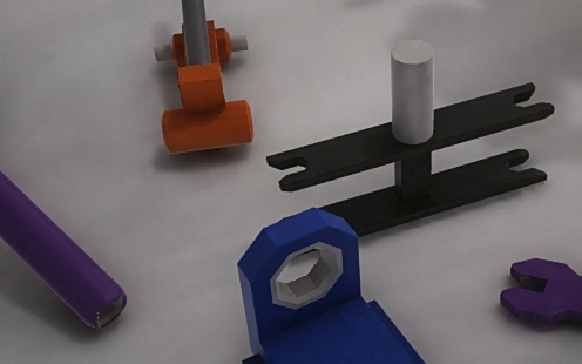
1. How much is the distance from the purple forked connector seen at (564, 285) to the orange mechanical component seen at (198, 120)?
about 13.0 cm
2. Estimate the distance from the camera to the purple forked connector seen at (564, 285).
about 29.2 cm
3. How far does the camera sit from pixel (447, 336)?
about 28.9 cm
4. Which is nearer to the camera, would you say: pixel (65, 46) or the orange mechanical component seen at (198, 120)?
the orange mechanical component seen at (198, 120)
